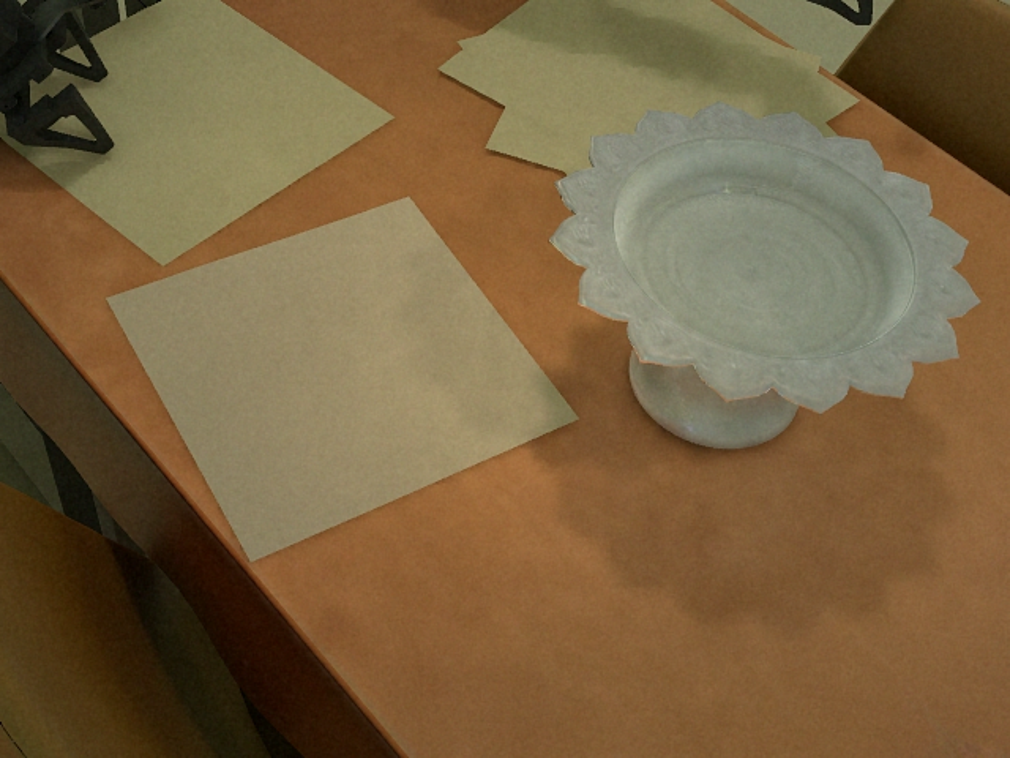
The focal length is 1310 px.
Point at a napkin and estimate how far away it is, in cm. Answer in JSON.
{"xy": [297, 346], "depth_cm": 105.6}
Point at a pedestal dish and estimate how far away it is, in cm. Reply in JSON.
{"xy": [834, 275], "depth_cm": 98.8}
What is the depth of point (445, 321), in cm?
108.9
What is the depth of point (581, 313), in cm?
111.2
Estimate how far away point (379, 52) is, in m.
1.306
